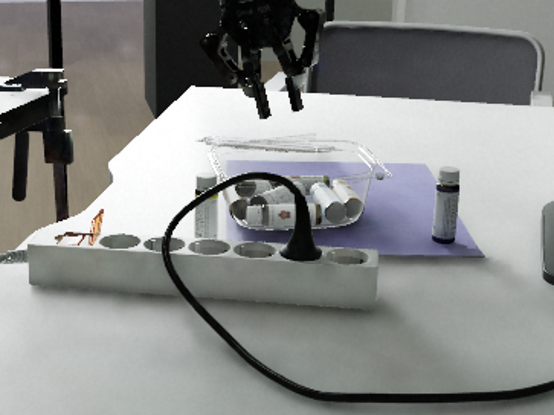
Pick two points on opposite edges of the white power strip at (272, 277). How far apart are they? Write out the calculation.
True size ≈ 5.7 cm
Edge pixels: (271, 302), (275, 242)
Size in the image = sqrt((275 - 271)^2 + (302 - 242)^2) = 60 px
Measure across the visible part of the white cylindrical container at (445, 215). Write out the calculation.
True size ≈ 6.4 cm
Edge pixels: (443, 244), (448, 184)
Size in the image = sqrt((448 - 443)^2 + (244 - 184)^2) = 60 px
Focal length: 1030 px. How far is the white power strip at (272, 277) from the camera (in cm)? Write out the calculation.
Depth = focal length * true size / size in the image = 1030 * 5.7 / 60 = 97.8 cm
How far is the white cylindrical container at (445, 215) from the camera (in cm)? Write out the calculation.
Depth = focal length * true size / size in the image = 1030 * 6.4 / 60 = 109.9 cm
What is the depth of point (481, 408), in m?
0.752
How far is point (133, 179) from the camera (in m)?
1.265
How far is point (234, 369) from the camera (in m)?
0.804
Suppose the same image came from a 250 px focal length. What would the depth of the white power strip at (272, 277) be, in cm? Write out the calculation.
Depth = focal length * true size / size in the image = 250 * 5.7 / 60 = 23.8 cm
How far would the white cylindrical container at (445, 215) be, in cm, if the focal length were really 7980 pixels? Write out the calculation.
Depth = focal length * true size / size in the image = 7980 * 6.4 / 60 = 851.2 cm
